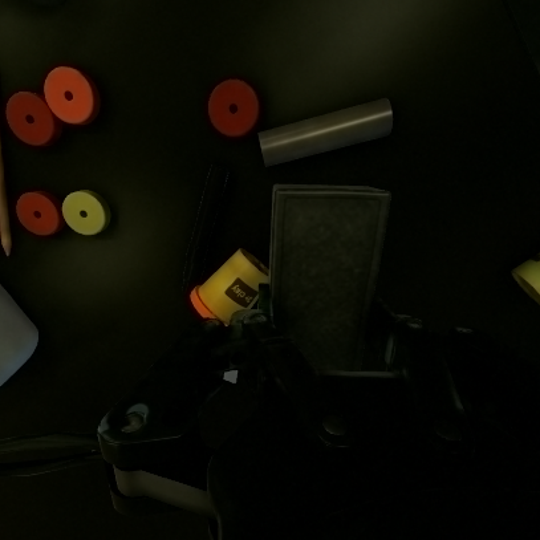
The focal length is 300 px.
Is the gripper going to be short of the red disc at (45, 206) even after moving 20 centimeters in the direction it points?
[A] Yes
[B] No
[B]

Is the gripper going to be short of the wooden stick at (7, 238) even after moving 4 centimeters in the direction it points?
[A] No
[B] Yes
[B]

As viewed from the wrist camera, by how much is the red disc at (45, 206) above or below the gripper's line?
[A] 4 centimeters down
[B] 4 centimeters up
[B]

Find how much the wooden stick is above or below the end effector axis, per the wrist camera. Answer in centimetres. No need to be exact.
1 centimeter up

